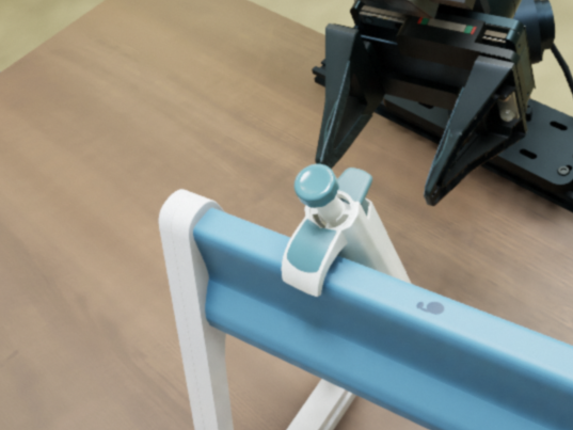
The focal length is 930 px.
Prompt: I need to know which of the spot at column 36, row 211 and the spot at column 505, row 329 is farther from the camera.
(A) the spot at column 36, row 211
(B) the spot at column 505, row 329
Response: (A)

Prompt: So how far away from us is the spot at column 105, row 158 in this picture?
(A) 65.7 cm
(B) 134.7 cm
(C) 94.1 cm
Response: (C)

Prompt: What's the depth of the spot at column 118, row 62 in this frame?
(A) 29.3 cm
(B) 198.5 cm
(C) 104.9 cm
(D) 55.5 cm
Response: (C)

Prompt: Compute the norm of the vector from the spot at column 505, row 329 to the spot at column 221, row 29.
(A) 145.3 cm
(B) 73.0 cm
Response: (B)

